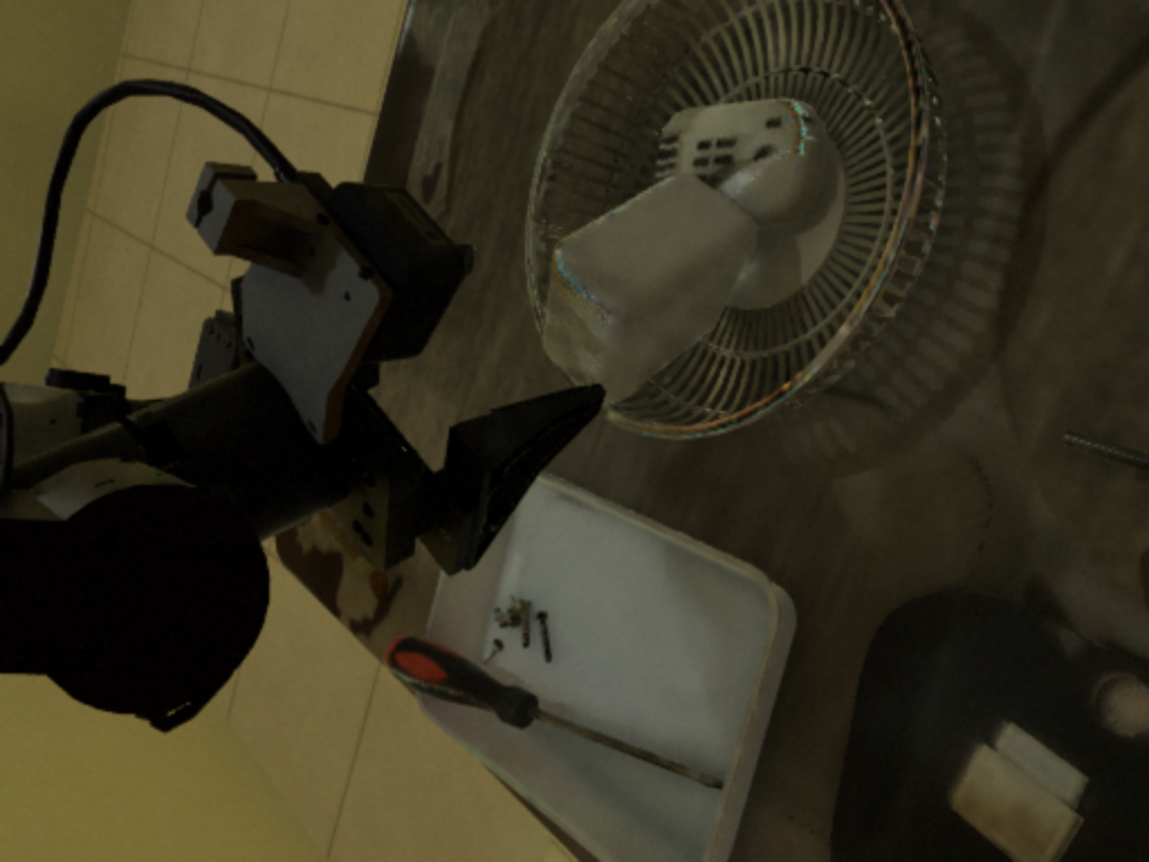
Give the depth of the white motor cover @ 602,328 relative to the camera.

~43.6 centimetres

